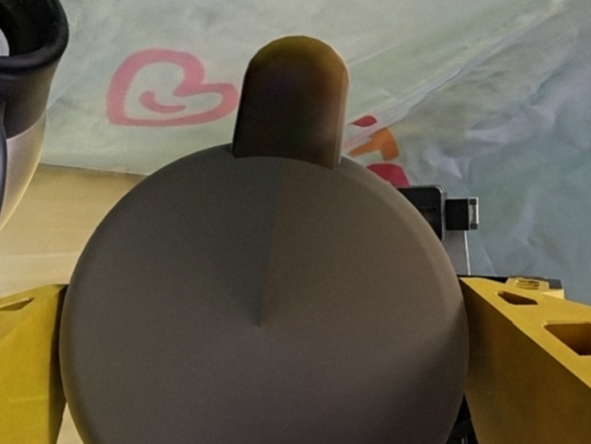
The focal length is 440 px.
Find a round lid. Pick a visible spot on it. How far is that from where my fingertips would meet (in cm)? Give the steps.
Where the fingertips would meet: at (258, 297), depth ≈ 9.9 cm
Round lid: at (206, 291), depth ≈ 8.5 cm
Ahead = object depth - fingertip depth = 8.5 - 9.9 = -1.4 cm
Right of the fingertips ≈ -1.0 cm
Down from the fingertips ≈ -0.4 cm
Total distance = sqrt(ahead^2 + right^2 + down^2) = sqrt((-1.4)^2 + (-1.0)^2 + (-0.4)^2) = 1.8 cm
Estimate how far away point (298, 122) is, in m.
0.093
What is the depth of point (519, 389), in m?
0.072
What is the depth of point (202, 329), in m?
0.084
